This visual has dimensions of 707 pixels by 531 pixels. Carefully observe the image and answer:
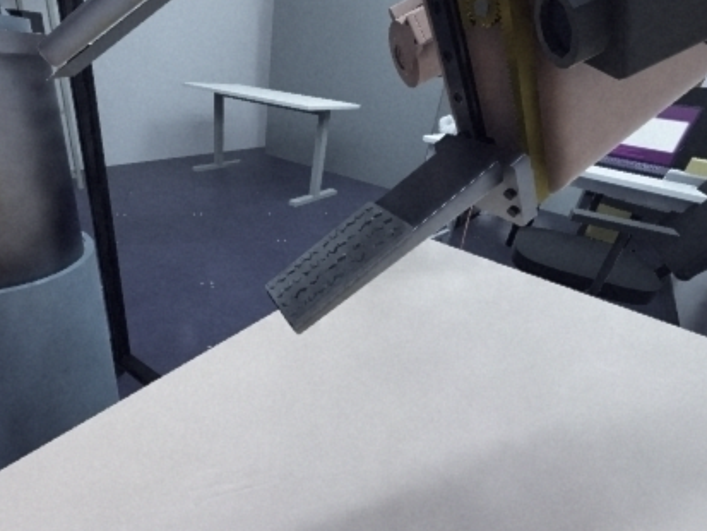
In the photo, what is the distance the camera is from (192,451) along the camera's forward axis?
0.222 m

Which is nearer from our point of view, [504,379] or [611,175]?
[504,379]

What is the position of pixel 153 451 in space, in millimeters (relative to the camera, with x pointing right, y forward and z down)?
(-122, 216, 113)

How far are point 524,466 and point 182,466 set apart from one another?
21.5 centimetres

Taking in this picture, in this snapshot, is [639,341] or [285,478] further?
[639,341]

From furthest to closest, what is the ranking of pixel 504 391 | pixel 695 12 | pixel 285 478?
pixel 504 391 > pixel 285 478 > pixel 695 12

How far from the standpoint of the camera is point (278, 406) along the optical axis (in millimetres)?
267

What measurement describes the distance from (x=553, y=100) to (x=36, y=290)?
1.332 ft

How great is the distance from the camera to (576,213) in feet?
4.316

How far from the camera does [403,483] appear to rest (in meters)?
0.236

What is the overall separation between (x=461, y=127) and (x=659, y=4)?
0.259ft

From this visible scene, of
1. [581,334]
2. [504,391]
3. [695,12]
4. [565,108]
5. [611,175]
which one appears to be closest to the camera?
[695,12]

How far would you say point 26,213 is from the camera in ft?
0.995

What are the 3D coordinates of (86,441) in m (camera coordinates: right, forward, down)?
(-0.162, 0.211, 0.107)

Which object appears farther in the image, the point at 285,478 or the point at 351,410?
the point at 351,410

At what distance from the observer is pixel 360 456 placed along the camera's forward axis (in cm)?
24.7

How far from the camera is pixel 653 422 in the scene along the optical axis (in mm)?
335

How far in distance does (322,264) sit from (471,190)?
5.4 cm

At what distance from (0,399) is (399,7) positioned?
55.8 centimetres

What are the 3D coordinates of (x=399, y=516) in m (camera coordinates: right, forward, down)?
(0.023, 0.218, 0.139)

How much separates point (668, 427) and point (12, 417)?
583 mm

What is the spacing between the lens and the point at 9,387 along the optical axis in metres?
0.334

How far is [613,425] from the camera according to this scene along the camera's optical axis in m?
0.322
